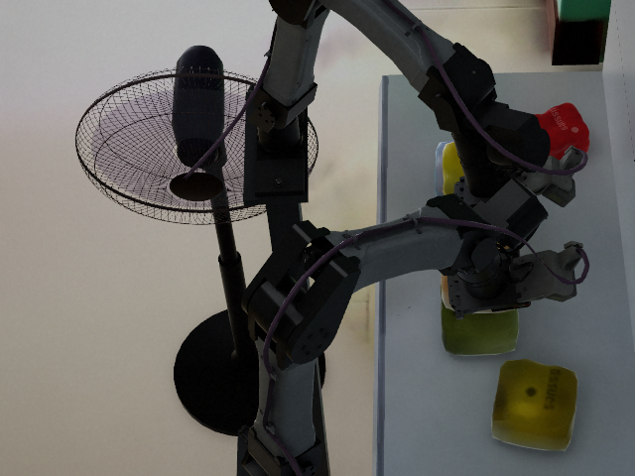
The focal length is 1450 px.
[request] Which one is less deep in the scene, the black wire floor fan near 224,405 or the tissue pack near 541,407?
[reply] The tissue pack.
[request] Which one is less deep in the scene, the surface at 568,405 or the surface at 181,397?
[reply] The surface at 568,405.
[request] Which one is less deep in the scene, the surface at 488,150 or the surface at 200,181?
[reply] The surface at 488,150.
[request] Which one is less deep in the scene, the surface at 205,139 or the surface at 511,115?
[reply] The surface at 511,115.
